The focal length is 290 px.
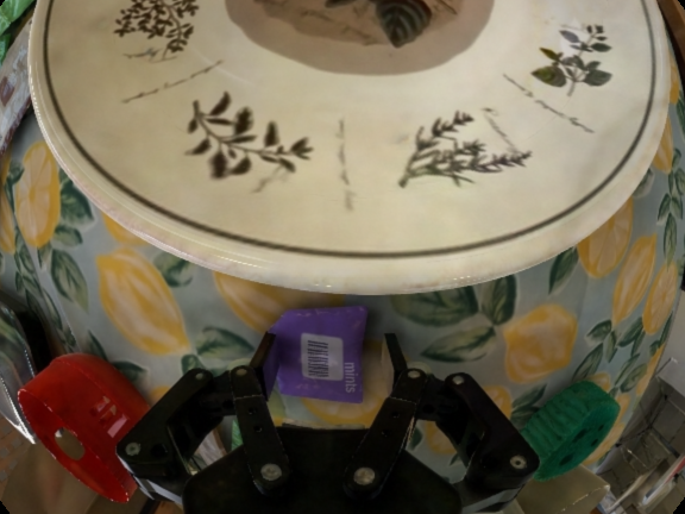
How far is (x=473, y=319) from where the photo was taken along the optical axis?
15.9cm

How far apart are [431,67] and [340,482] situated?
16.9cm

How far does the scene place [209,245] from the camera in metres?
0.07

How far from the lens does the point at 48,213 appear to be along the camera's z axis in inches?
5.47

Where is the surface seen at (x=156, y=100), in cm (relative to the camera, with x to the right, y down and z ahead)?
(-8.2, -6.8, 9.6)

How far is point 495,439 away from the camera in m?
0.07

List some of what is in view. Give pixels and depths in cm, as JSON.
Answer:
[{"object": "small purple packet", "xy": [325, 359], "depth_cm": 15.5}, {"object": "red hollow cylinder", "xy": [66, 395], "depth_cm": 11.3}, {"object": "green sponge", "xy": [585, 421], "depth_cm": 14.4}]

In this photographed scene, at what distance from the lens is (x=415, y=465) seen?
0.234 ft

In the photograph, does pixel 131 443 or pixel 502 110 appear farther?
pixel 502 110

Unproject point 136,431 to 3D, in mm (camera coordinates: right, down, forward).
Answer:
(-72, 62, 71)

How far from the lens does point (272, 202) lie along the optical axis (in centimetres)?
9.1

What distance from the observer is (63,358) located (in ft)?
0.46

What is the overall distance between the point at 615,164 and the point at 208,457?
0.30 meters

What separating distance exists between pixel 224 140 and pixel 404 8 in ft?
0.37

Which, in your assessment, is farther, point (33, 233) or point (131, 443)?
point (33, 233)

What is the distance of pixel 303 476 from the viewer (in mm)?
68

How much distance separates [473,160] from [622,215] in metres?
0.16
